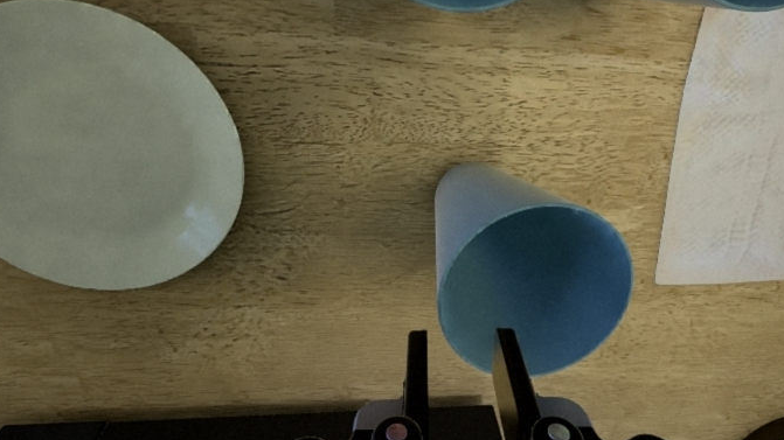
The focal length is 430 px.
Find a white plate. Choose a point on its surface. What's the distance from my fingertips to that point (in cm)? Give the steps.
Where the fingertips would meet: at (460, 350), depth ≈ 14.6 cm
White plate: at (94, 155), depth ≈ 26.0 cm
Forward = object depth - fingertip depth = 26.0 - 14.6 = 11.4 cm
Right of the fingertips ≈ -21.2 cm
Down from the fingertips ≈ -7.5 cm
Distance = sqrt(forward^2 + right^2 + down^2) = sqrt(11.4^2 + (-21.2)^2 + (-7.5)^2) = 25.2 cm
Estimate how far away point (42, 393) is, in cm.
31.6
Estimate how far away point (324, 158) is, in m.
0.28
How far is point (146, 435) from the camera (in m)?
0.30
